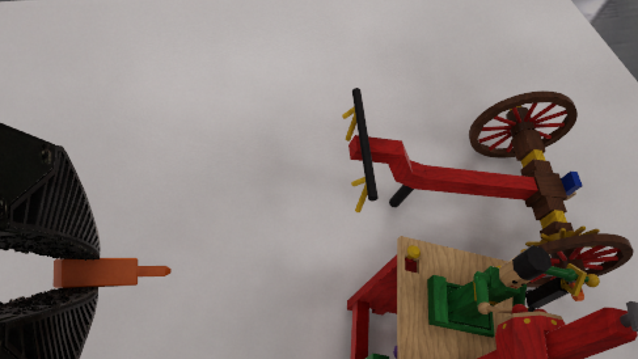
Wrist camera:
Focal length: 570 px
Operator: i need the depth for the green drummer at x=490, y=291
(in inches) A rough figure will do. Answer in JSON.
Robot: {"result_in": 13}
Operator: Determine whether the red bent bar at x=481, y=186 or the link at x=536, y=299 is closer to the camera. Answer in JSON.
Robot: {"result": "link"}
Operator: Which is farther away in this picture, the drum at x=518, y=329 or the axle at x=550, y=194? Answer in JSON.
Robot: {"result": "axle"}
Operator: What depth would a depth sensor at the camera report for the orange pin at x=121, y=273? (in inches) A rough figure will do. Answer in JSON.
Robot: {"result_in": 8}
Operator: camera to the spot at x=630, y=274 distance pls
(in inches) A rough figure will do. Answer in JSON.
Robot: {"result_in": 23}
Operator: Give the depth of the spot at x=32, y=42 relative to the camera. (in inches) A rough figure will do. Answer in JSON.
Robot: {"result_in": 19}
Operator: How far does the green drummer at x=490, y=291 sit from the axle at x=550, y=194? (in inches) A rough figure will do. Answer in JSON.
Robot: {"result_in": 9}
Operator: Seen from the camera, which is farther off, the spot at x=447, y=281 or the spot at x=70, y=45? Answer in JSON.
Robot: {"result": "spot at x=70, y=45"}
